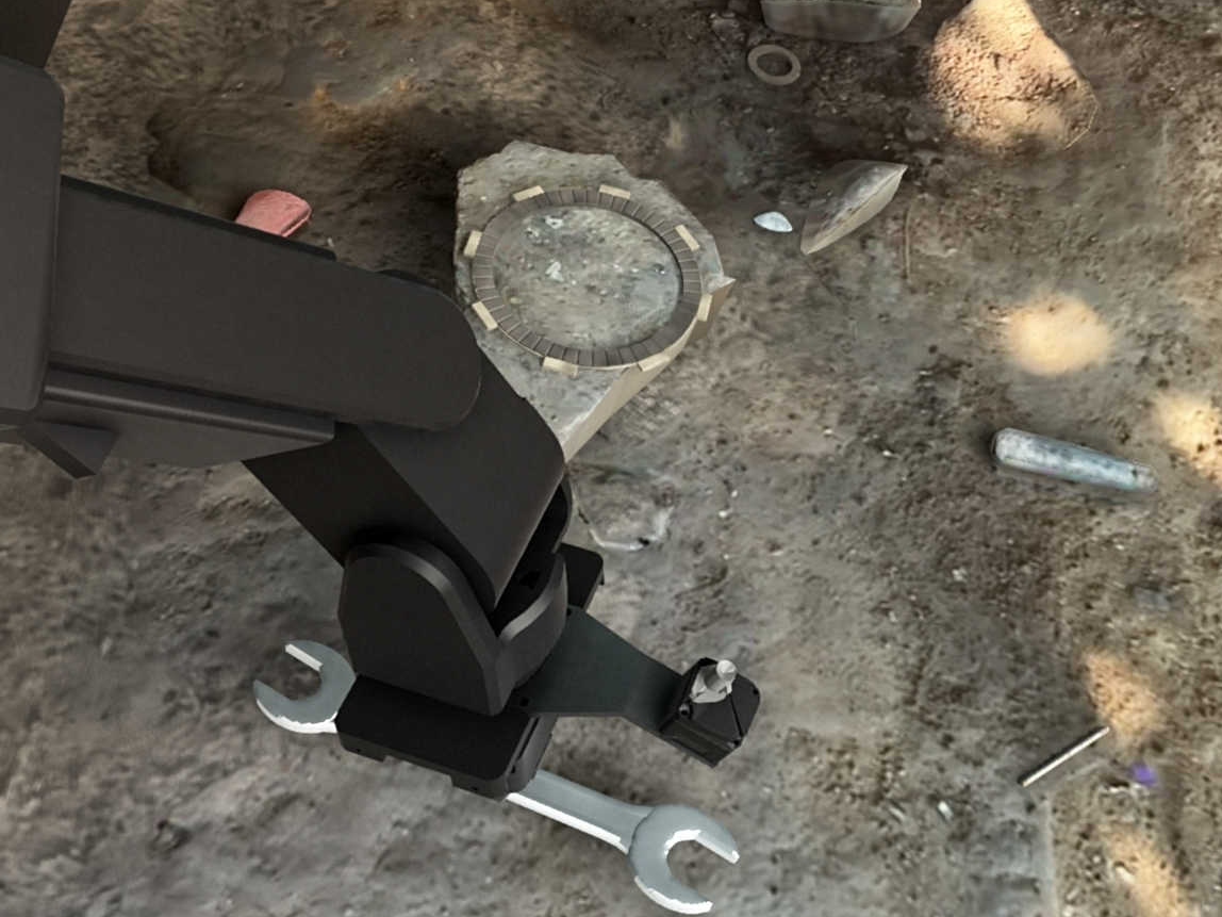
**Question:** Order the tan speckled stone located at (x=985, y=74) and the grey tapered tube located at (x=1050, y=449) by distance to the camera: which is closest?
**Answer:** The grey tapered tube

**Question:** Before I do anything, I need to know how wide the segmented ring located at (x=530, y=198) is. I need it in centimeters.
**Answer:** 11 cm

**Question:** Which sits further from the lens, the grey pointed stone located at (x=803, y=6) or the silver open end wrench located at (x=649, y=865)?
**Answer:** The grey pointed stone

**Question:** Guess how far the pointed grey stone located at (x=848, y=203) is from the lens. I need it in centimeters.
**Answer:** 90 cm

